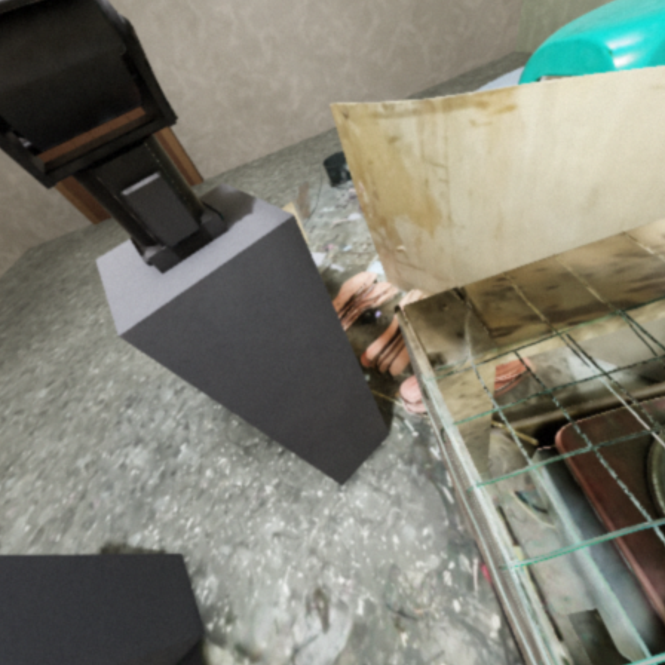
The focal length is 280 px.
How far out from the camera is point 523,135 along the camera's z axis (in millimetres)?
322

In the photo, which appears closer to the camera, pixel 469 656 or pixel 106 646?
pixel 106 646

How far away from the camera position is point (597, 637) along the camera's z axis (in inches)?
14.57

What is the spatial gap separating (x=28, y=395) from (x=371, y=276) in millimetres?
1395

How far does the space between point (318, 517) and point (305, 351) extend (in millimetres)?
433

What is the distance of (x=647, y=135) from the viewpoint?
0.263m

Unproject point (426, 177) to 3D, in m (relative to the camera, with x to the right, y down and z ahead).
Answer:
(0.155, -0.254, 0.442)

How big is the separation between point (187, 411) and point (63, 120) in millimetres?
819

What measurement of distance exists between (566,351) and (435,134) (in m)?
0.519

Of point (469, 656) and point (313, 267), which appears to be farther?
point (469, 656)

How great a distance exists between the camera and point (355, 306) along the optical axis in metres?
0.806

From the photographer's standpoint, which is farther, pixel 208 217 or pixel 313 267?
pixel 313 267

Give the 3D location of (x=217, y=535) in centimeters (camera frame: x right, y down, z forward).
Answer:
(-23.2, 41.2, 60.0)

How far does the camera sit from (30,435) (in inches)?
39.46

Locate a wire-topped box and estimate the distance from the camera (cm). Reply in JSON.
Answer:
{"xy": [502, 319], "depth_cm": 16.0}

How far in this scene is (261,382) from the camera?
27.8 centimetres

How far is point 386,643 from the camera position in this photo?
0.436 meters

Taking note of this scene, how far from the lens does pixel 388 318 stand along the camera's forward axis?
79.2cm
